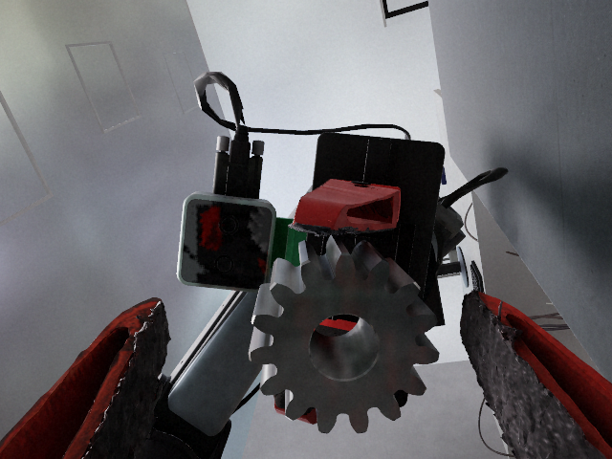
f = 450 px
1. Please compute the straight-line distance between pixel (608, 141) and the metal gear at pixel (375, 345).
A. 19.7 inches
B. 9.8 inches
B
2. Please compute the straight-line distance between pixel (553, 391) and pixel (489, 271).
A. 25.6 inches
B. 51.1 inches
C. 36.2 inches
B
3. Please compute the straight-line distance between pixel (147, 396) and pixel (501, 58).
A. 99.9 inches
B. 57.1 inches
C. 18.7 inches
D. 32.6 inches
C
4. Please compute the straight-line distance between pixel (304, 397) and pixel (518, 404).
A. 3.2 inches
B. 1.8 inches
B
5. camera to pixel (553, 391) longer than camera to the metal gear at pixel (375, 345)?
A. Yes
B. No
B
